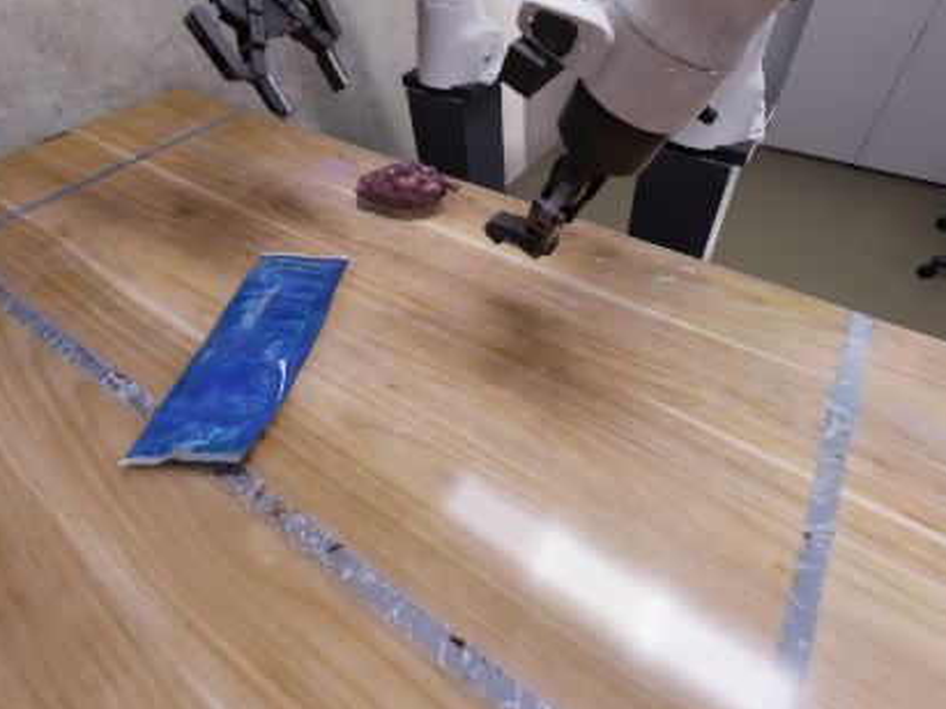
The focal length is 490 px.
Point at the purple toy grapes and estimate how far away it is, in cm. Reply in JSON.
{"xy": [410, 187], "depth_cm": 62.8}
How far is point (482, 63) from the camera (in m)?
0.94
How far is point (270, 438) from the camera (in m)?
0.43
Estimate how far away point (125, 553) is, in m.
0.37
